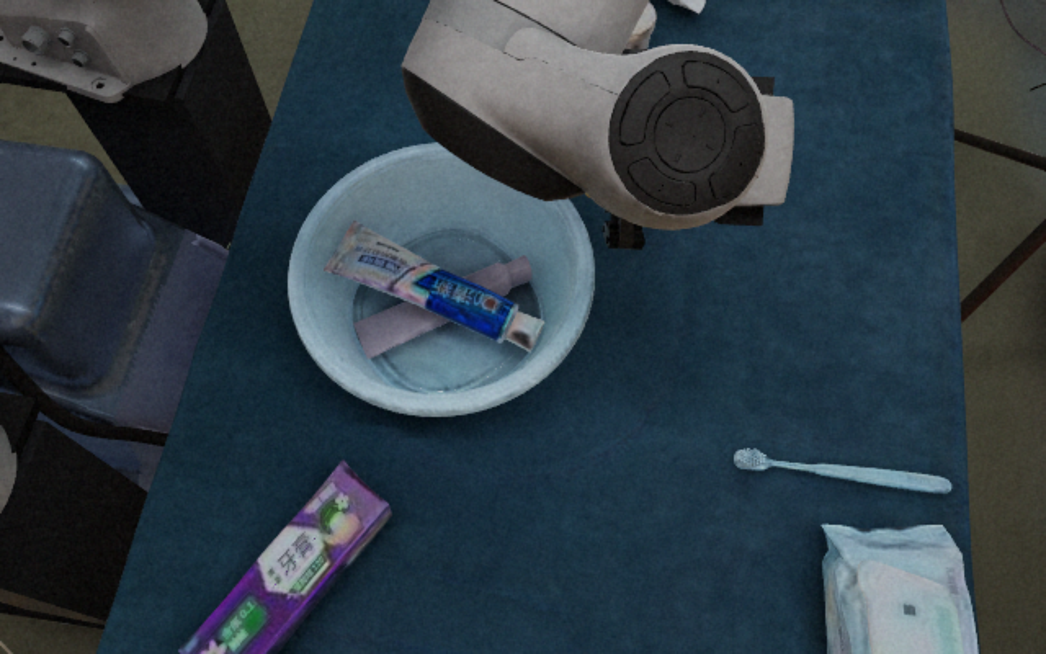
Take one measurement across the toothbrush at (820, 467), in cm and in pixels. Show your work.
Actual size ≈ 18.6 cm
Edge pixels: (734, 456), (950, 484)
Size in the image = √((950 − 734)² + (484 − 456)²) = 218 px
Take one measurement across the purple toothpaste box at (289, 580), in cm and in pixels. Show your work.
Actual size ≈ 6.0 cm
Edge pixels: (260, 556), (316, 604)
Size in the image = √((316 − 260)² + (604 − 556)²) = 74 px
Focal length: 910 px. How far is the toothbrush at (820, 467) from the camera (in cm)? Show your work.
Depth = focal length × actual size ÷ size in the image = 910 × 18.6 ÷ 218 = 77.6 cm
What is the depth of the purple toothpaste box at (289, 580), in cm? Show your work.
Depth = focal length × actual size ÷ size in the image = 910 × 6.0 ÷ 74 = 73.8 cm
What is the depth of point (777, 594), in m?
0.741
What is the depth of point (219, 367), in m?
0.819
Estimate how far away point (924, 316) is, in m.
0.849
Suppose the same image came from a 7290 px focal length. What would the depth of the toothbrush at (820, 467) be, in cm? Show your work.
Depth = focal length × actual size ÷ size in the image = 7290 × 18.6 ÷ 218 = 622.0 cm
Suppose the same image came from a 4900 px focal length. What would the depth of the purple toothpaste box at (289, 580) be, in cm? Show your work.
Depth = focal length × actual size ÷ size in the image = 4900 × 6.0 ÷ 74 = 397.3 cm
